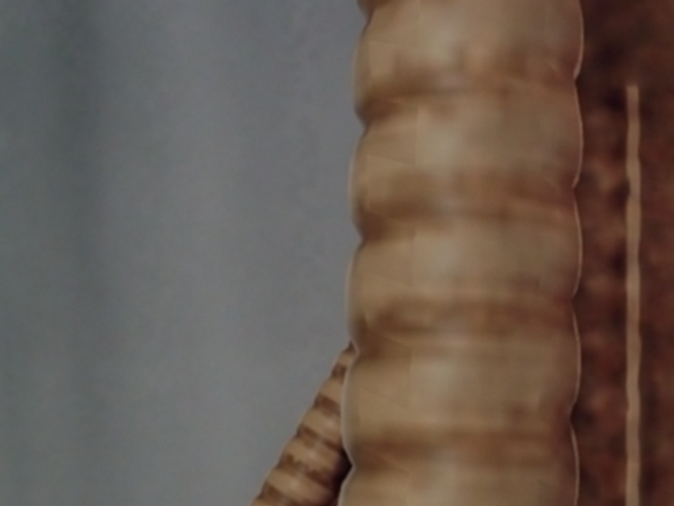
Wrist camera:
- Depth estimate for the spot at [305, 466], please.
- It's about 19.3cm away.
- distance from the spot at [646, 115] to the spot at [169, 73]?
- roughly 17.8cm
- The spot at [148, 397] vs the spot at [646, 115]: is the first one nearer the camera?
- no
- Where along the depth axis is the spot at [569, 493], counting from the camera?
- That's 6.8cm.
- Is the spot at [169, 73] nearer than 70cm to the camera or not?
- yes
